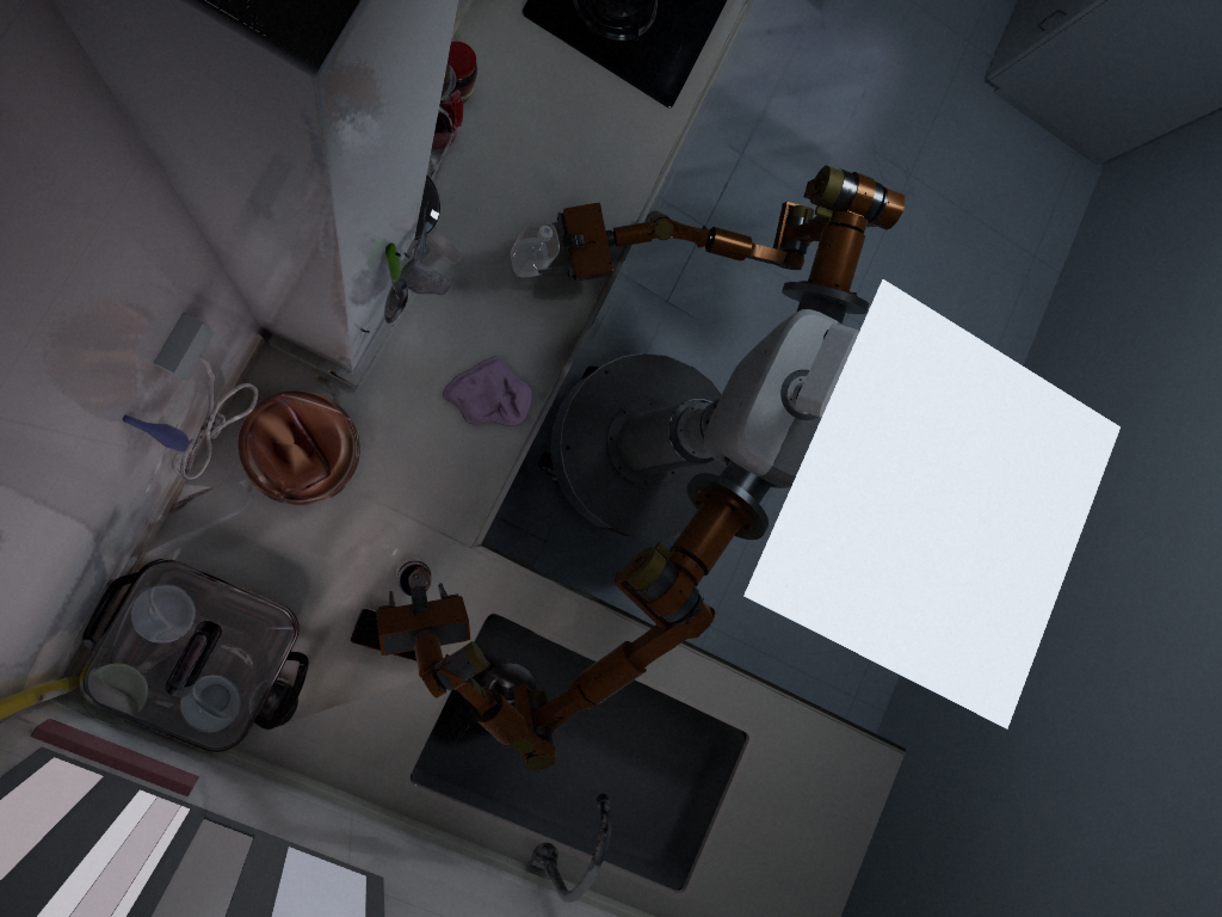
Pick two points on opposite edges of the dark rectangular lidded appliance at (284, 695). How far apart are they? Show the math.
True size ≈ 15.6 cm
Edges: (267, 729), (305, 655)
Apparent size = sqrt((305 - 267)^2 + (729 - 655)^2) = 83 px
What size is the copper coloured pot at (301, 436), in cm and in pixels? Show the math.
True size ≈ 24.8 cm
Edges: (237, 448), (360, 448)
Apparent size = 360 - 237 = 123 px
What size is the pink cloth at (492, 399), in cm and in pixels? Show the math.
True size ≈ 16.7 cm
Edges: (465, 371), (517, 424)
Apparent size = sqrt((517 - 465)^2 + (424 - 371)^2) = 74 px
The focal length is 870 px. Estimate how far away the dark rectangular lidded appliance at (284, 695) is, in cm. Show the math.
Depth = focal length * true size / apparent size = 870 * 15.6 / 83 = 163.5 cm
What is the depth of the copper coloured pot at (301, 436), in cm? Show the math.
Depth = focal length * true size / apparent size = 870 * 24.8 / 123 = 175.4 cm
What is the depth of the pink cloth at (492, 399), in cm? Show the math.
Depth = focal length * true size / apparent size = 870 * 16.7 / 74 = 196.3 cm
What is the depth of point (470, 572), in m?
1.948
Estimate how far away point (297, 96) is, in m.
0.598
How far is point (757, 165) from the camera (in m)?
3.067
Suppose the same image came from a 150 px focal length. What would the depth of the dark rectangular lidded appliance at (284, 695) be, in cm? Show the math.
Depth = focal length * true size / apparent size = 150 * 15.6 / 83 = 28.2 cm
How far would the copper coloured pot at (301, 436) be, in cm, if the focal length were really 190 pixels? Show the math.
Depth = focal length * true size / apparent size = 190 * 24.8 / 123 = 38.3 cm
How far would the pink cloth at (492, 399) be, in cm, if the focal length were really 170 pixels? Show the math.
Depth = focal length * true size / apparent size = 170 * 16.7 / 74 = 38.4 cm
